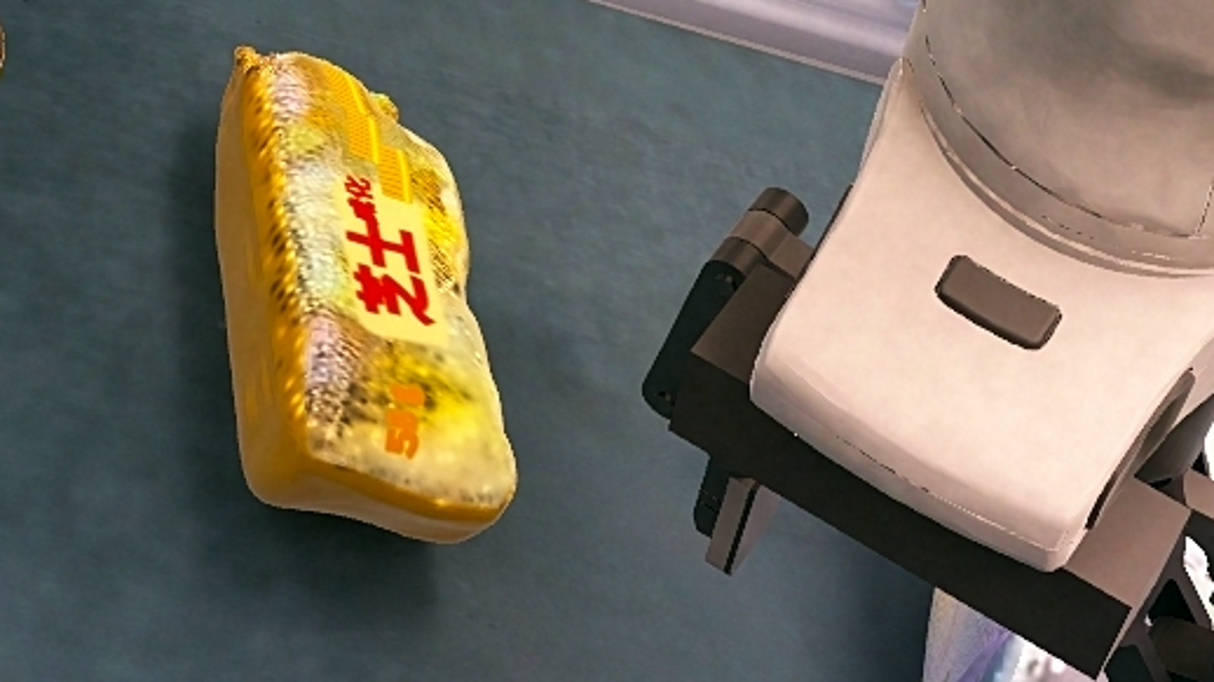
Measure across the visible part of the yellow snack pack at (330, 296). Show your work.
Real span: about 6.4 cm
Edge pixels: (225, 308), (465, 281)
Span in pixels = sqrt((465 - 225)^2 + (308 - 281)^2) = 242 px
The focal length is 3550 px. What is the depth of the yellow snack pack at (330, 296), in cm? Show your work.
Depth = focal length * real span / span in pixels = 3550 * 6.4 / 242 = 93.9 cm
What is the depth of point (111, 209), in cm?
98.1
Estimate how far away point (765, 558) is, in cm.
97.5
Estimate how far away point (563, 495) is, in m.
0.961
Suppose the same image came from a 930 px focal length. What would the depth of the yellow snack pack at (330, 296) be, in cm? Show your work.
Depth = focal length * real span / span in pixels = 930 * 6.4 / 242 = 24.6 cm
